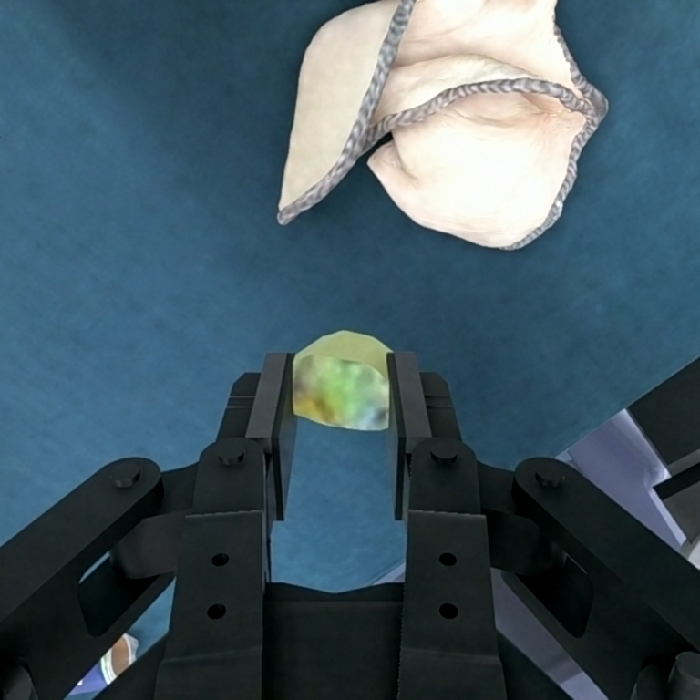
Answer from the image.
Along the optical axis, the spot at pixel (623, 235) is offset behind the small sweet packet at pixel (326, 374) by 7.4 inches.
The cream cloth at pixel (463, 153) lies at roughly 10.9 inches from the camera.
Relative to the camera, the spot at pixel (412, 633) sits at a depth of 3.4 inches.
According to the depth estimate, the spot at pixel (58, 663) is 4.1 inches from the camera.
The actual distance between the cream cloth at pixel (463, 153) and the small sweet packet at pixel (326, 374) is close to 6.2 inches.
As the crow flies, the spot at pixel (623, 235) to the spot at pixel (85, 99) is 10.6 inches.
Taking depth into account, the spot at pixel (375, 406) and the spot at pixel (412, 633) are 3.0 inches apart.
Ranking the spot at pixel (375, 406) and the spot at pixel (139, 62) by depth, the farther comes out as the spot at pixel (139, 62).
